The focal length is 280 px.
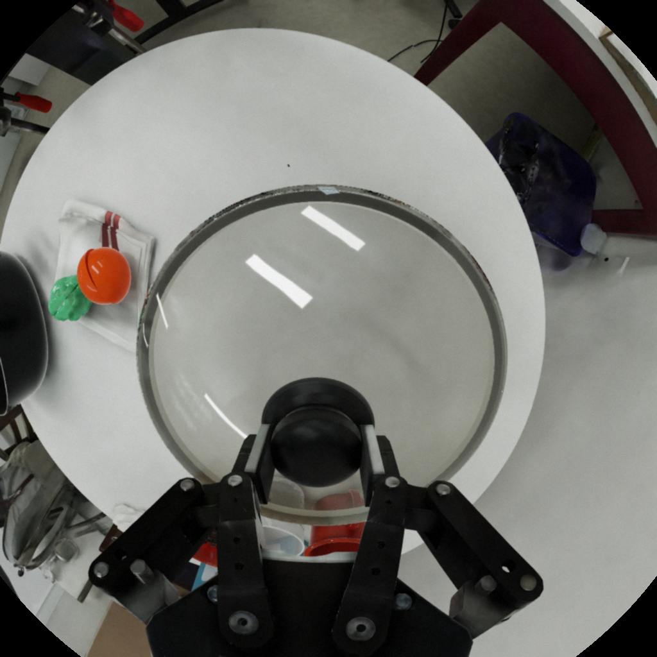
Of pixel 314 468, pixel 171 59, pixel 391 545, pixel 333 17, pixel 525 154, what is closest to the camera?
pixel 391 545

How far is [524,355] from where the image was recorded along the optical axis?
0.899ft

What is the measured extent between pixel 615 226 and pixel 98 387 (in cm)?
120.6

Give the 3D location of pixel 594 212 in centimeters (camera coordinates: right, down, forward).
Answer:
(78.4, -34.3, 52.1)

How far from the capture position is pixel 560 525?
1.010 feet

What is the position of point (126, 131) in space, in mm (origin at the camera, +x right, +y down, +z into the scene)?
(-225, -220, 204)

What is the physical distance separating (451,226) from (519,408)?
242mm

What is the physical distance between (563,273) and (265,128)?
0.943 metres

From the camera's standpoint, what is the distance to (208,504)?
8.4cm

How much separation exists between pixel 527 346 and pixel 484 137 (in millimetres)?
1017

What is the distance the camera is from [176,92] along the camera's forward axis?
0.636ft

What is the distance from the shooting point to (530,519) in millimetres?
375

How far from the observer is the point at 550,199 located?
27.67 inches

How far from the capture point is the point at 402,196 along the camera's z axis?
23.1 cm

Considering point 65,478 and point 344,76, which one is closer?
point 344,76

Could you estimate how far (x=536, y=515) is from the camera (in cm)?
36.9

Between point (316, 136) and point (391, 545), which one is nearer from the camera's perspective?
point (391, 545)
